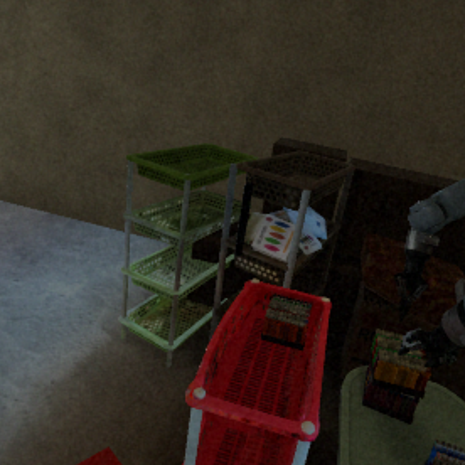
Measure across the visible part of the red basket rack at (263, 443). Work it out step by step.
Physical span ≈ 24.8 cm
Edge pixels: (190, 421), (307, 451)
Span in the image = √((307 − 190)² + (451 − 421)²) = 121 px
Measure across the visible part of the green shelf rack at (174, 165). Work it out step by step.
Physical span ≈ 90.1 cm
Edge pixels: (140, 336), (195, 145)
Span in the image = √((195 − 140)² + (336 − 145)²) = 199 px
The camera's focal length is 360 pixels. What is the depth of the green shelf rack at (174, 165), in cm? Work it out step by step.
Distance = focal length × physical span ÷ span in the image = 360 × 90.1 ÷ 199 = 163.0 cm
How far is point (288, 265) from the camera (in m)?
1.179
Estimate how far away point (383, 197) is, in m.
1.623
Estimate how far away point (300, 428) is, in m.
0.710
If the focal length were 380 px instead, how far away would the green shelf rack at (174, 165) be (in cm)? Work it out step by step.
Distance = focal length × physical span ÷ span in the image = 380 × 90.1 ÷ 199 = 172.1 cm
